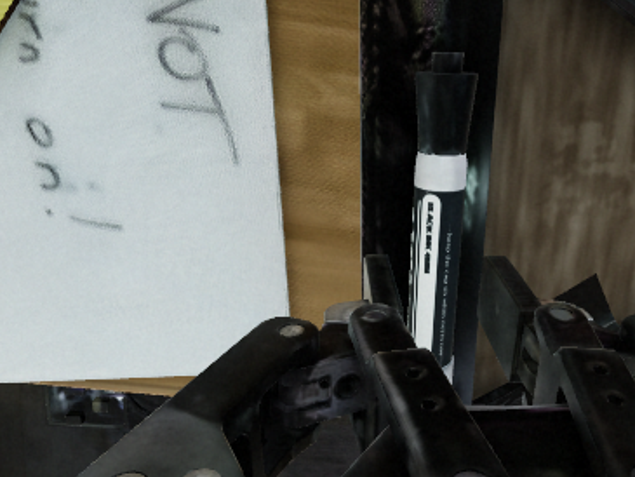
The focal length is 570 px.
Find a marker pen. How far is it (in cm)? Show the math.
Location: (430, 324)
Edges: (410, 266), (459, 268)
Span in pixels = √((459 − 410)² + (268 − 266)²) = 49 px
Actual span ≈ 1.6 cm
Depth = focal length × actual span / span in pixels = 570 × 1.6 / 49 = 18.6 cm
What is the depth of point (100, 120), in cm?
36.3
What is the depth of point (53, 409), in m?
1.291
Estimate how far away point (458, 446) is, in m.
0.082
